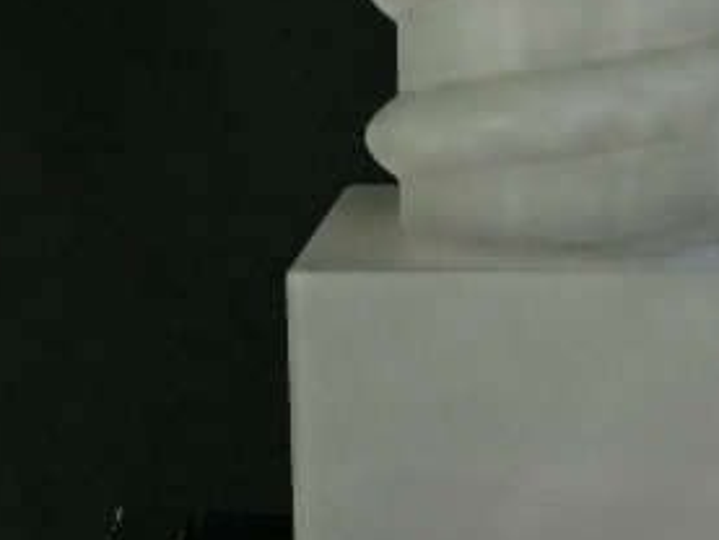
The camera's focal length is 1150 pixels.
Estimate the camera's range to point (489, 177).
[a] 0.02 m
[b] 0.06 m
[c] 0.03 m
[d] 0.01 m
Answer:
b
Estimate how far from the lens point (185, 107) is.
[a] 0.08 m
[b] 0.14 m
[c] 0.26 m
[d] 0.04 m
Answer:
b
Which has the lower depth value, point (686, 289) or point (32, 201)?
[a] point (32, 201)
[b] point (686, 289)
Answer:
b
How far back from the lens is point (294, 118)?
[a] 0.27 m
[b] 0.14 m
Answer:
b
